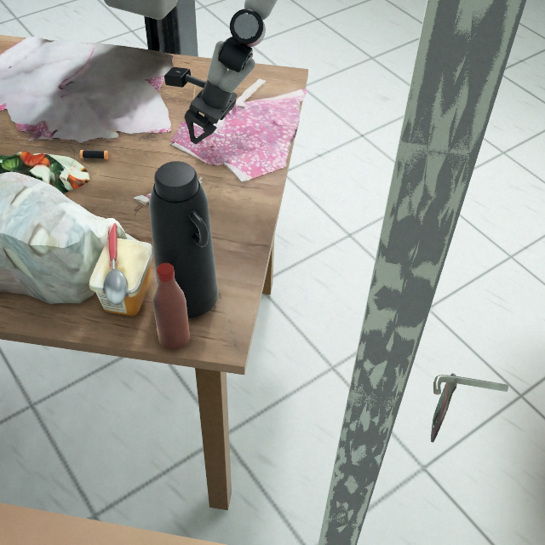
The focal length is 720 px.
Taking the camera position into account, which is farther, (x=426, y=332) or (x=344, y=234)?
(x=344, y=234)

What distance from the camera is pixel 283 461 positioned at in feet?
6.440

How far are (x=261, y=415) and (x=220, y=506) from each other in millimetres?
297

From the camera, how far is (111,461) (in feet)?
6.405

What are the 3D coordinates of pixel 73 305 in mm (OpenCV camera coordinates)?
(-360, 59, 1307)

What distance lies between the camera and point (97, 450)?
197.1cm

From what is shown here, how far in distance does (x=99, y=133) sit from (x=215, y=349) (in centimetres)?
64.3

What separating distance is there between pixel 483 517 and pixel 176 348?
1.078 metres

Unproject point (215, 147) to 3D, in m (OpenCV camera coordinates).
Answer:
(-0.127, -0.275, 1.595)

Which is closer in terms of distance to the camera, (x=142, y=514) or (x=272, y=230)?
(x=272, y=230)

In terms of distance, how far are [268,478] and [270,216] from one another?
810mm

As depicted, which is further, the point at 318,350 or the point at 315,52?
the point at 315,52

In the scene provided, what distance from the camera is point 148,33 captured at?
191.3cm

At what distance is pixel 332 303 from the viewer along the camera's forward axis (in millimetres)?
2322

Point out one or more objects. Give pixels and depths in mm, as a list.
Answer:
- dark red bottle (170,309): 1162 mm

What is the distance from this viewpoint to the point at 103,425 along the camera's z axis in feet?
6.631

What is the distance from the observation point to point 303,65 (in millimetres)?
3187

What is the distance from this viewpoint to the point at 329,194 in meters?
2.652
